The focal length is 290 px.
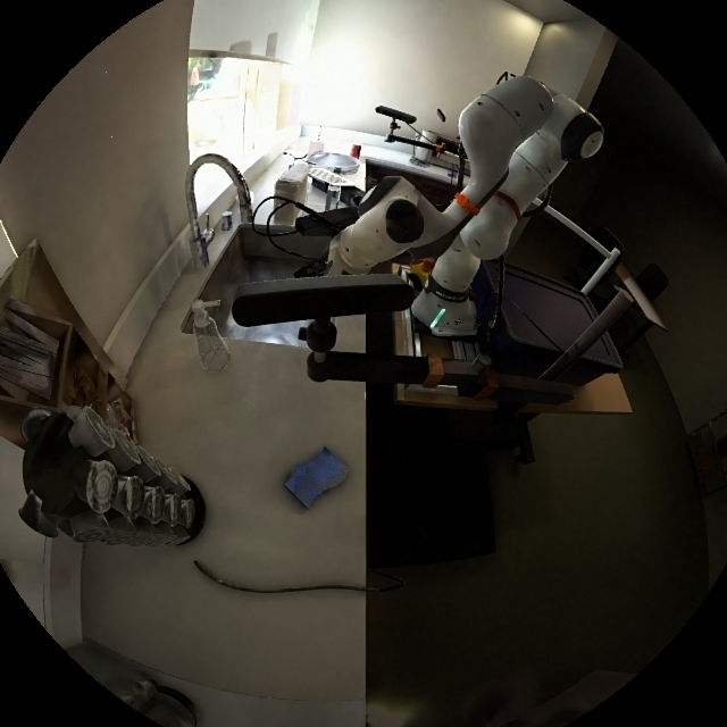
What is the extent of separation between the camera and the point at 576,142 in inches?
11.27

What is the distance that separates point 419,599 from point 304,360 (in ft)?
4.218

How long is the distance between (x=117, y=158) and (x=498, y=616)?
2.300 metres

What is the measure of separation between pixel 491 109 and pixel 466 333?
24.97 inches

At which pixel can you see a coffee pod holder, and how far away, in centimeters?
(130,494), 20.6 centimeters

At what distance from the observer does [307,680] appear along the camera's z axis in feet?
0.910

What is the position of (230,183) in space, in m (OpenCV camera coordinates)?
(-0.561, -0.756, 0.944)

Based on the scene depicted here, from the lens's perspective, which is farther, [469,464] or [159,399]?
[469,464]

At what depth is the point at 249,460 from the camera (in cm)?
51.0

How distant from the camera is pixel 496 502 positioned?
1.398 meters

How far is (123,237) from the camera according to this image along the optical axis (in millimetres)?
447

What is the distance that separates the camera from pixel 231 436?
52.7cm

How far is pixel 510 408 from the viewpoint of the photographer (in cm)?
74.0

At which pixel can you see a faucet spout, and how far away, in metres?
[208, 158], 0.467 metres

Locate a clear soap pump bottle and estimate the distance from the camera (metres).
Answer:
(209, 347), 0.534 metres

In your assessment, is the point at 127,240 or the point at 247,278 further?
the point at 247,278

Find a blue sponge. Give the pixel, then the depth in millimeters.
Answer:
[308,484], 490 millimeters

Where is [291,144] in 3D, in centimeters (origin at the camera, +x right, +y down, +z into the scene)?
(-55.7, -169.0, 170.9)

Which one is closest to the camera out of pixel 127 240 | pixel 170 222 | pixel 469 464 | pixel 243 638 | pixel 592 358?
pixel 243 638

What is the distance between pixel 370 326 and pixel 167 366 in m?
1.480

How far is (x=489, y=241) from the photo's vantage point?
512 mm
